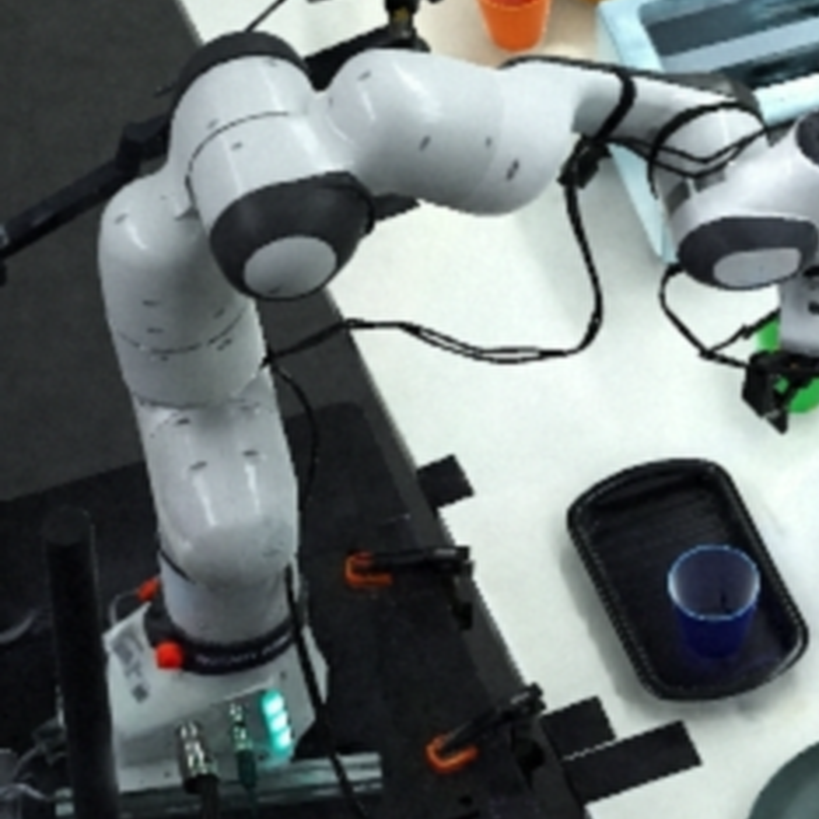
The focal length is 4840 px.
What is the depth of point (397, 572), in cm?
420.7
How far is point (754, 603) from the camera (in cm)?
414.6
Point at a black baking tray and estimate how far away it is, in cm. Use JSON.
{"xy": [638, 502], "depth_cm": 428.9}
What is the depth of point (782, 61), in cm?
455.3
